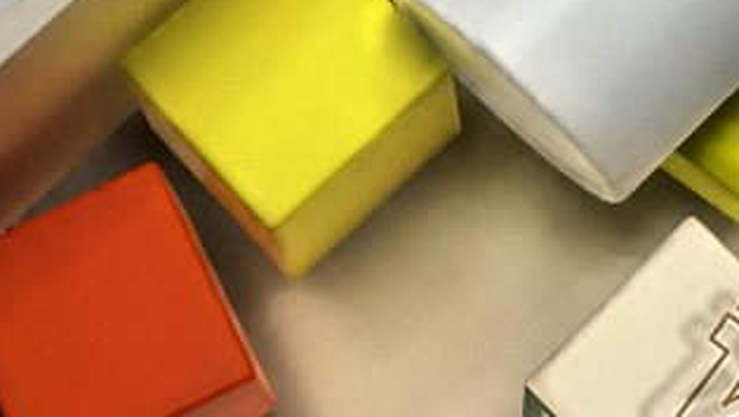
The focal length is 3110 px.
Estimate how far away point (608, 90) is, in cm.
36.4
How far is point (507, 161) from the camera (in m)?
0.41
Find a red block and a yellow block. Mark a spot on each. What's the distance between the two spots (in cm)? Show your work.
Red block: at (43, 316), depth ≈ 37.5 cm
Yellow block: at (316, 83), depth ≈ 38.5 cm
Offset across the image ≈ 4.2 cm
Depth offset = 38.5 - 37.5 = 1.0 cm
Straight-line distance = √(offset across the image² + depth offset²) = √(4.2² + 1.0²) = 4.3 cm
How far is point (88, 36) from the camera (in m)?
0.37
